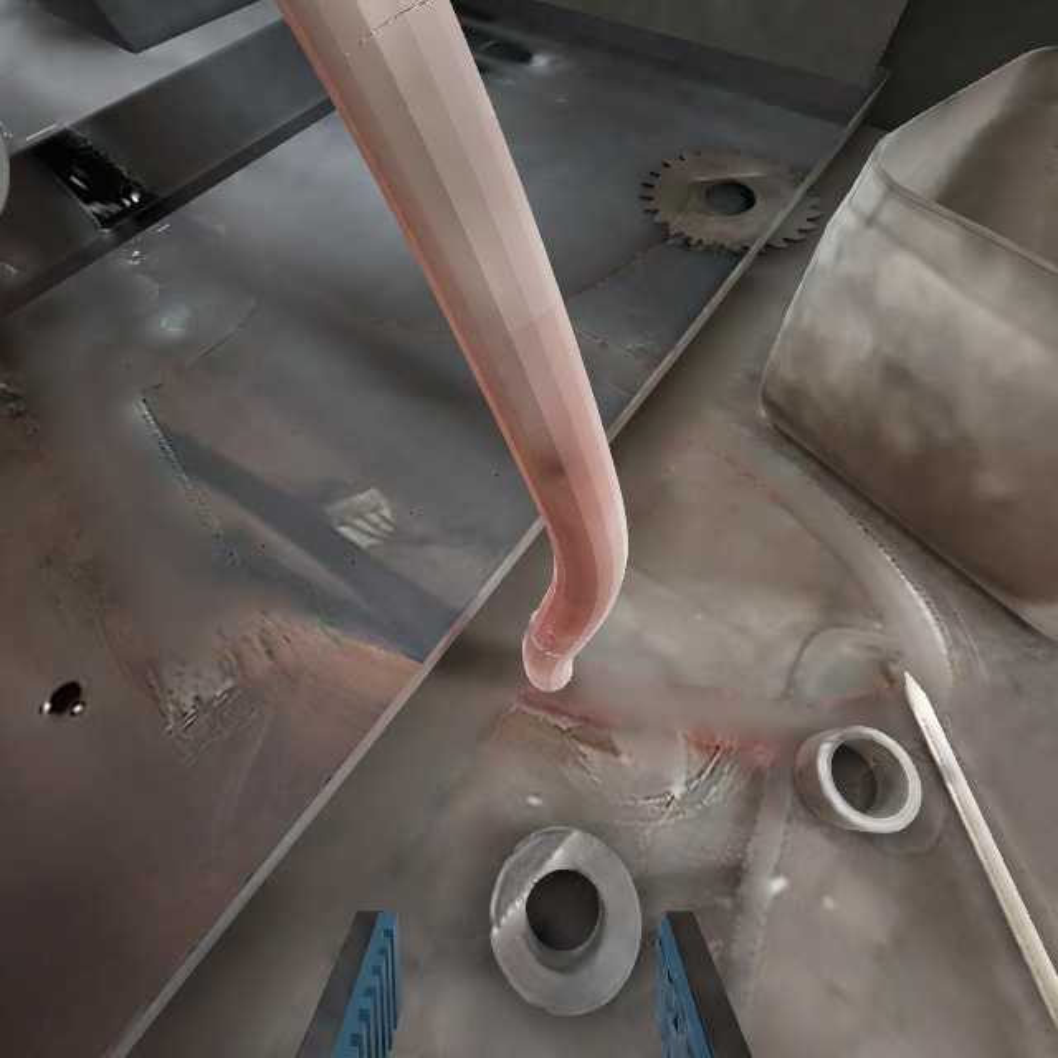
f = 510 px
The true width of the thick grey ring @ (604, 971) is 43 mm.
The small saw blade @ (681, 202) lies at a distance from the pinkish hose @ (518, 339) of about 307 mm.
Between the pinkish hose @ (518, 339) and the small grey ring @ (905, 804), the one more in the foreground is the pinkish hose.
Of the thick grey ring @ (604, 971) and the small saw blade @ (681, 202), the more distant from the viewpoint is the small saw blade.
